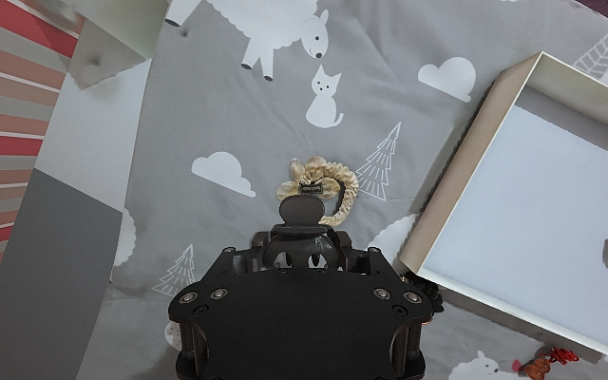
### Find the gripper-frame vertical offset from the pointing axis to the orange gourd pendant located at column 536, row 370.
Measured in the wrist cam image, the orange gourd pendant located at column 536, row 370's vertical distance from the end effector's aim line is 217 mm down.

### Could you tell me how far to the left or right the orange gourd pendant located at column 536, row 370 is from the fingers?
The left/right displacement of the orange gourd pendant located at column 536, row 370 relative to the tool tip is 315 mm right.

### What is the projected distance from the fingertips to the orange gourd pendant located at column 536, row 370 along the approach direction?
Measured along the approach axis, the fingertips are short of the orange gourd pendant located at column 536, row 370 by 80 mm.

